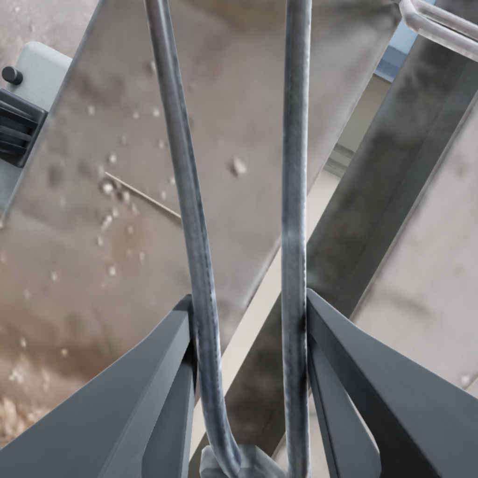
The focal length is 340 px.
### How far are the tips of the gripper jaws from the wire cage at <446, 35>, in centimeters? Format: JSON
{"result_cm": 13.6}

